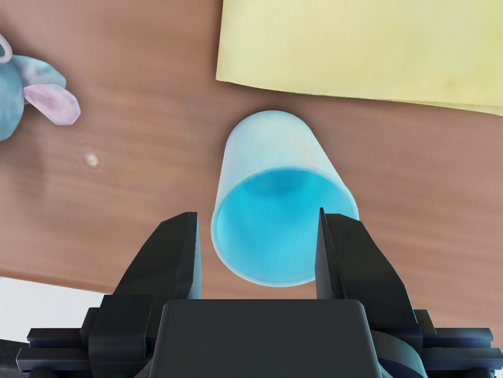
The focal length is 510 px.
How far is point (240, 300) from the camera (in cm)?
6.9
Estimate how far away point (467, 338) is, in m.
0.107
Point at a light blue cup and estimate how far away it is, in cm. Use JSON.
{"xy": [260, 215], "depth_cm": 21.3}
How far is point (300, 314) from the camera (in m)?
0.067
